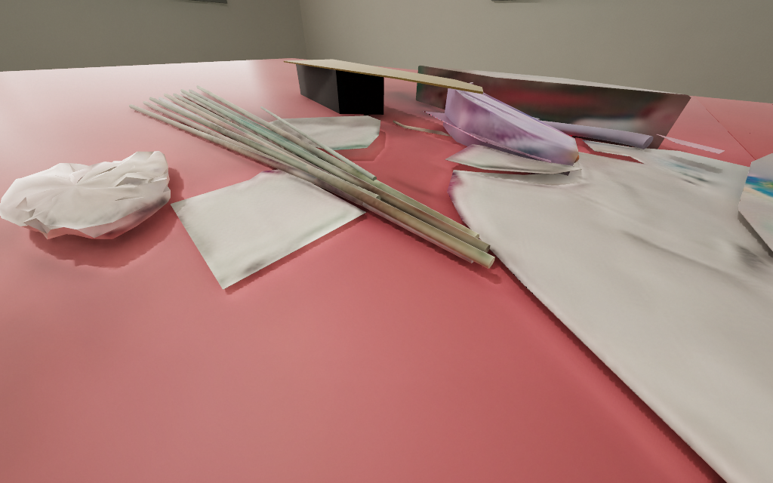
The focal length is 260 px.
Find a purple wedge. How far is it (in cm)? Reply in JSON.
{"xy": [525, 134], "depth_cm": 24.3}
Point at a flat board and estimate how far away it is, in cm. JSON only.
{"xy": [394, 73], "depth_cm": 34.8}
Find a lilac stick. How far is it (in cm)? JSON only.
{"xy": [618, 136], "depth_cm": 29.6}
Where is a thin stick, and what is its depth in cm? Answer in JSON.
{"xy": [206, 130], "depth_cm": 32.1}
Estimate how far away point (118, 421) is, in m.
0.09
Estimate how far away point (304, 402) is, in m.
0.09
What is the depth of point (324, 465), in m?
0.08
